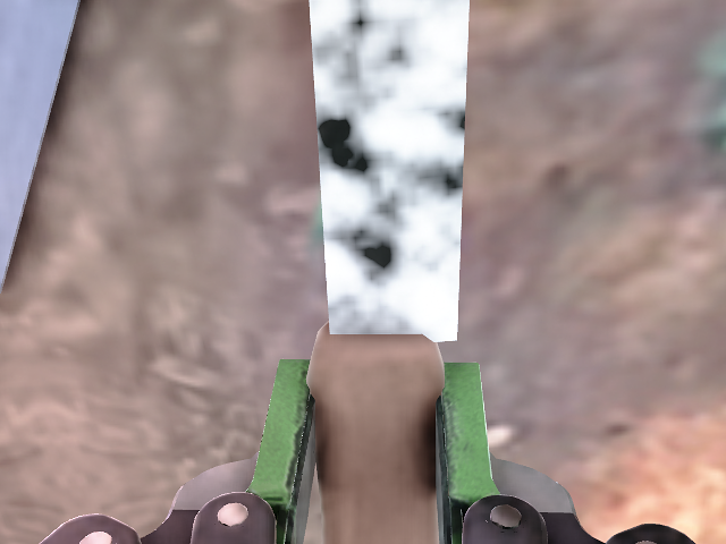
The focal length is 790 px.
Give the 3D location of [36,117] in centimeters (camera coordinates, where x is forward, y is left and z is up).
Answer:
(24.8, 10.3, 4.9)

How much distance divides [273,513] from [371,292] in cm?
4.2

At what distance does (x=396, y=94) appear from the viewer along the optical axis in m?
0.123

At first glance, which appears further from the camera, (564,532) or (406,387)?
(406,387)

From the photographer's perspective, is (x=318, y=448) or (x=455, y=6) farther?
(x=318, y=448)

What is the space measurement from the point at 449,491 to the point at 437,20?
71 mm

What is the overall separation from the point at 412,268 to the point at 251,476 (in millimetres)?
44

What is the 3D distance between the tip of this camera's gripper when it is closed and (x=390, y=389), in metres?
0.022

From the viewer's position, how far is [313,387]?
0.143 meters

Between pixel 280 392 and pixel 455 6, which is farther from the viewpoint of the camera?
pixel 280 392

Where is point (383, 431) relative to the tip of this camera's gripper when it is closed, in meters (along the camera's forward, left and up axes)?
(-0.017, -0.001, -0.001)

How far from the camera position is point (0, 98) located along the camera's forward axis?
24.4cm

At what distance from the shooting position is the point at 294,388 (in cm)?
14.6

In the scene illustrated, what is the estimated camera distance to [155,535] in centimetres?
11.8

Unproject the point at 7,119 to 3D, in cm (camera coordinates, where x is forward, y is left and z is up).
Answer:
(24.7, 11.1, 4.8)

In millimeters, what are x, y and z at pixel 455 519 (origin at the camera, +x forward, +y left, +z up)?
(118, -14, -37)

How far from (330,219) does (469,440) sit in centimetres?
4.4

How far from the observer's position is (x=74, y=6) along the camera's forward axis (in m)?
0.232

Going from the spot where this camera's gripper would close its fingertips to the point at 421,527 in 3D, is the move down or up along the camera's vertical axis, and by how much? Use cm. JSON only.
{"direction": "down", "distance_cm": 2.3}

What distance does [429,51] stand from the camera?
0.393ft

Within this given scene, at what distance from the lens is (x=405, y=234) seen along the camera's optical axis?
0.438 ft

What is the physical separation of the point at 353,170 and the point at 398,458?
0.054 meters

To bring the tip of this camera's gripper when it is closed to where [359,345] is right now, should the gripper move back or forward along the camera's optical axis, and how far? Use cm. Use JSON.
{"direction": "back", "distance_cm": 1.9}

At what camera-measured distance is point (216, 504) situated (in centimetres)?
11.6
